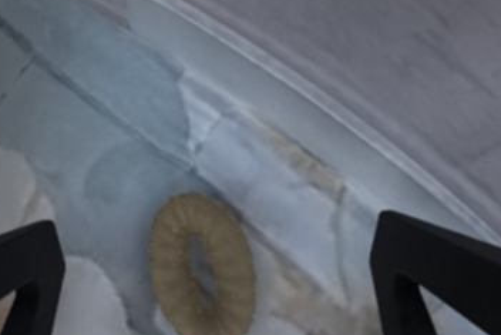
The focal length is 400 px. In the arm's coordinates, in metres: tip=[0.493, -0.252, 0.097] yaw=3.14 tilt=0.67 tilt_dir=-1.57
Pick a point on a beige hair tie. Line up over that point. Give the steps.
Beige hair tie: pixel (177, 307)
Where the gripper would land: (217, 245)
Gap right in the picture ~ -0.011 m
Gap up in the picture ~ -0.018 m
Picture right, in the arm's axes = (cos(yaw), sin(yaw)) = (cos(3.14), sin(3.14)) = (-1.000, 0.002)
Picture up, in the arm's axes = (-sin(yaw), cos(yaw)) = (-0.002, -1.000)
Move = gap right * picture right + gap up * picture up = -0.011 * (-1.000, 0.002) + (-0.018) * (-0.002, -1.000) = (0.011, 0.018) m
Target = tip + move = (0.493, -0.252) + (0.011, 0.018) = (0.504, -0.234) m
Distance to move = sqrt(0.011**2 + 0.018**2) = 0.021 m
Already lined up (within 0.02 m)? 0.021 >= 0.02, so no
